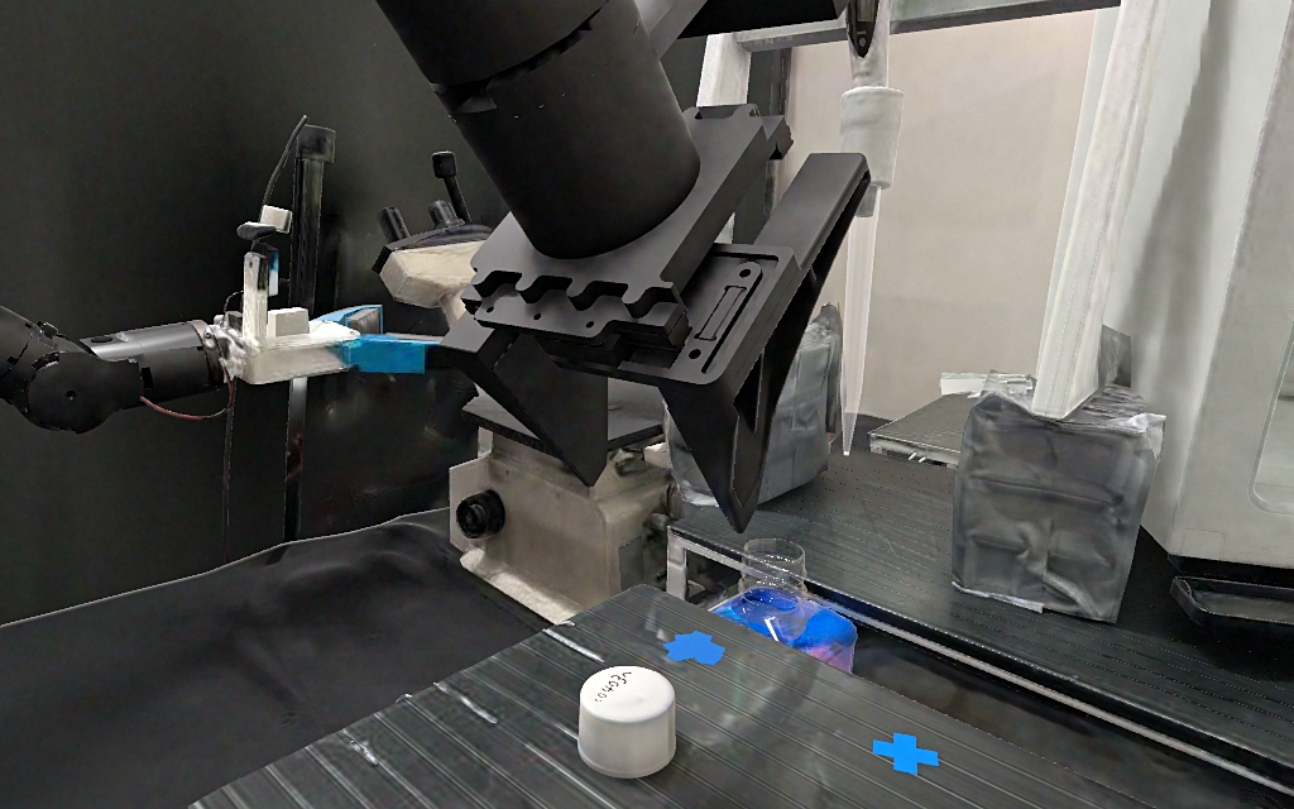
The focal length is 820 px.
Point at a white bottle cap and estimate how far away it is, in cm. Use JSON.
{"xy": [616, 743], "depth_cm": 31.7}
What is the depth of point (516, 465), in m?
0.771
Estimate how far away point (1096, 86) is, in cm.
63.9
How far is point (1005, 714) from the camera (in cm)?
61.7
